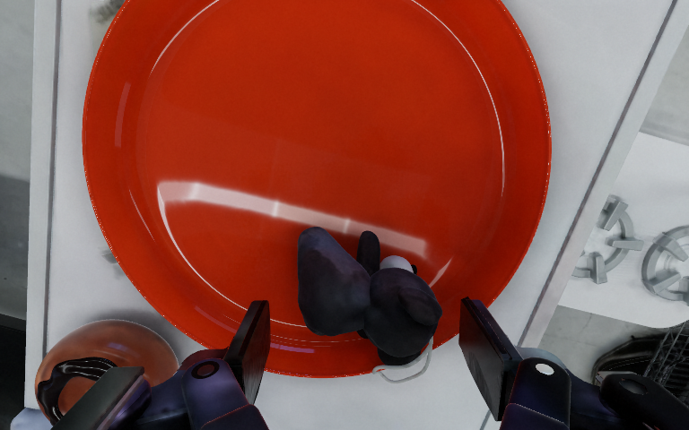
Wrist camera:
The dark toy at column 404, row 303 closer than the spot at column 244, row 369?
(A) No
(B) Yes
(A)
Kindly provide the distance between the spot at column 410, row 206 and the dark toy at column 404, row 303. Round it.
2 inches
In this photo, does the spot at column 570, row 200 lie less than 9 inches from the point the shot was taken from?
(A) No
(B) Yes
(B)
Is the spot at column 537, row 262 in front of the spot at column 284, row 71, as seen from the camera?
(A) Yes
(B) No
(B)
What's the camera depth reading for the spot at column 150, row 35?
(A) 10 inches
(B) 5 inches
(B)
